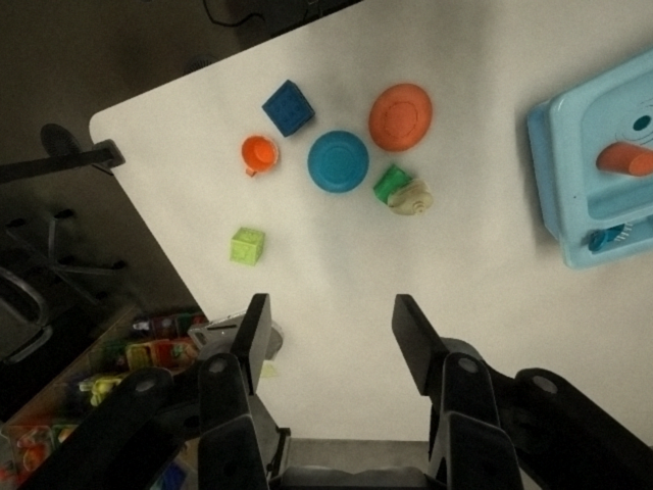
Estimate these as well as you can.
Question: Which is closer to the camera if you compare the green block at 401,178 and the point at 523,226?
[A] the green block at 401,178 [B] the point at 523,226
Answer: A

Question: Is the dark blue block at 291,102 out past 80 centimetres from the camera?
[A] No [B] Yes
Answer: A

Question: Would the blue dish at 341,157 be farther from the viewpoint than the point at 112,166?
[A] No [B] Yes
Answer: A

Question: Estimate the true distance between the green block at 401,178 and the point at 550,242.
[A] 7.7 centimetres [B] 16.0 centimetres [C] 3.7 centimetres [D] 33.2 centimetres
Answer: D

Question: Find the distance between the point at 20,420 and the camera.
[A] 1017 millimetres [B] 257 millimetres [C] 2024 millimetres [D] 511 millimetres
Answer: A

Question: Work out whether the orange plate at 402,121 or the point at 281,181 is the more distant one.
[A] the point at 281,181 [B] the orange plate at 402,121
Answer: A

